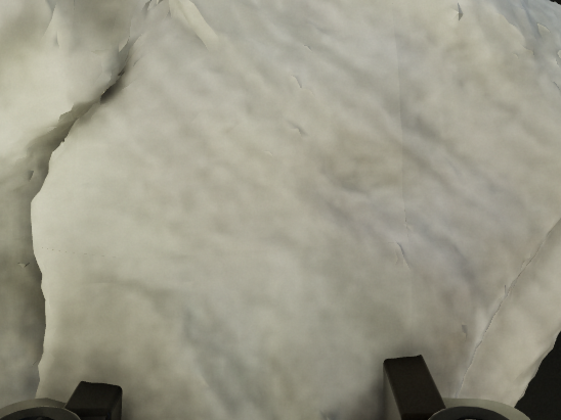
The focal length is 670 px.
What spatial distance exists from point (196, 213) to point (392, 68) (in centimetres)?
4.0

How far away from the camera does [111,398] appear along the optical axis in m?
0.09

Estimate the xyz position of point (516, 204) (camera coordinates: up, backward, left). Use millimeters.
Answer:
(1, -112, -40)

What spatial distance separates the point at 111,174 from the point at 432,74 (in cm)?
5.5

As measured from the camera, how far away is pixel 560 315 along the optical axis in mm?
128

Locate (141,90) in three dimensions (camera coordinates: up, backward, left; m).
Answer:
(0.019, -0.103, 0.021)

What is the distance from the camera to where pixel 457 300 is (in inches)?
4.26

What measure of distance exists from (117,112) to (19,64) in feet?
0.05

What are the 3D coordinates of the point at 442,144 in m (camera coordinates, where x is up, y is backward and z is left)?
(0.011, -0.111, -0.027)

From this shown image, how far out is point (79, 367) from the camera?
3.86 inches

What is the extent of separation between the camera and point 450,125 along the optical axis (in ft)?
0.37

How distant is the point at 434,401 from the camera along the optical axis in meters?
0.09

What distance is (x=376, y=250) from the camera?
0.11 metres

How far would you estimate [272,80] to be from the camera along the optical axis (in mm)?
104

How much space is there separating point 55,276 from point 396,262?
0.05 meters

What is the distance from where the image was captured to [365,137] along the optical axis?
0.11 metres

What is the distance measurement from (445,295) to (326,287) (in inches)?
0.77
